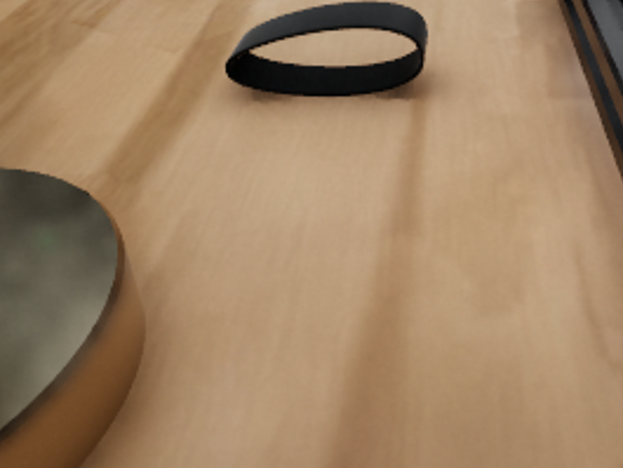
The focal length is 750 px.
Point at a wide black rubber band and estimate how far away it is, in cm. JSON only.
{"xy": [339, 78], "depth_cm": 23.8}
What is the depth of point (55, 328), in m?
0.127
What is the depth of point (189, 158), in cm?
20.7
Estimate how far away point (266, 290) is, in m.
0.159
